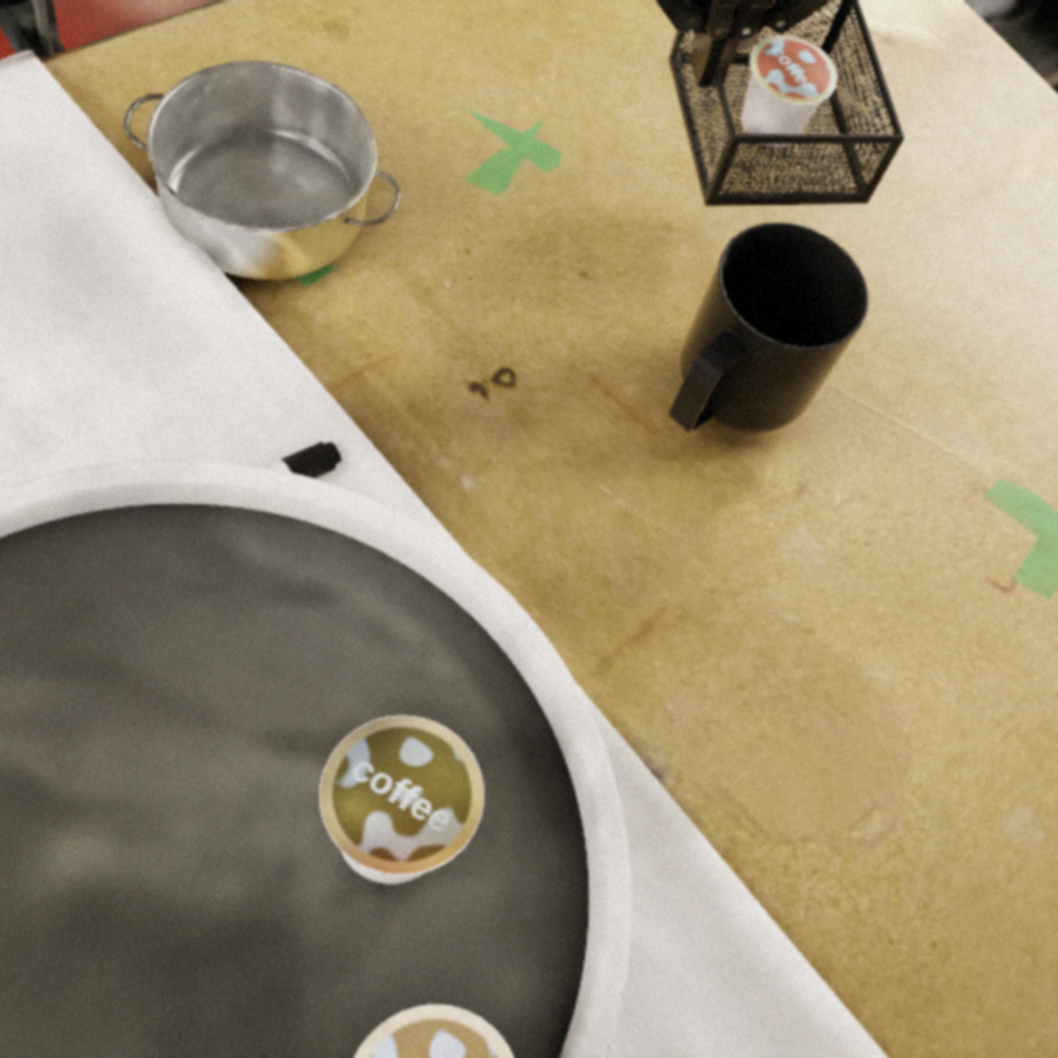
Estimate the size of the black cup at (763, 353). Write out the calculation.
Real span ≈ 12.2 cm
Edges: (727, 436), (817, 231)
Span in the image = √((817 - 727)² + (436 - 231)²) = 224 px
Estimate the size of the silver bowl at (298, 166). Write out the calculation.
Real span ≈ 12.8 cm
Edges: (216, 64), (315, 269)
Span in the image = √((315 - 216)² + (269 - 64)²) = 228 px
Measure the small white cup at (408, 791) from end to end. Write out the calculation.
Real span ≈ 5.1 cm
Edges: (327, 832), (475, 758)
Span in the image = √((475 - 327)² + (832 - 758)²) = 165 px
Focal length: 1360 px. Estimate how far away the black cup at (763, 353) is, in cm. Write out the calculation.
Distance from the camera = focal length · real span / span in the image = 1360 · 12.2 / 224 = 74.1 cm
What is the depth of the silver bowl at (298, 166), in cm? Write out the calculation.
Distance from the camera = focal length · real span / span in the image = 1360 · 12.8 / 228 = 76.4 cm
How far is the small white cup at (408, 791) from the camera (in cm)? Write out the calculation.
Distance from the camera = focal length · real span / span in the image = 1360 · 5.1 / 165 = 42.0 cm
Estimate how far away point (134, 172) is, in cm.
75.7
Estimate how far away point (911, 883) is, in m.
0.68
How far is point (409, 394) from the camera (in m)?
0.75
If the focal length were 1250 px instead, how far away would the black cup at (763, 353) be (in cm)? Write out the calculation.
Distance from the camera = focal length · real span / span in the image = 1250 · 12.2 / 224 = 68.1 cm
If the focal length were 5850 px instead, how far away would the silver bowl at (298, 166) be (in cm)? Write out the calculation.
Distance from the camera = focal length · real span / span in the image = 5850 · 12.8 / 228 = 328.4 cm
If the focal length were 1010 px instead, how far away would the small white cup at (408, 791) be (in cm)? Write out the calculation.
Distance from the camera = focal length · real span / span in the image = 1010 · 5.1 / 165 = 31.2 cm
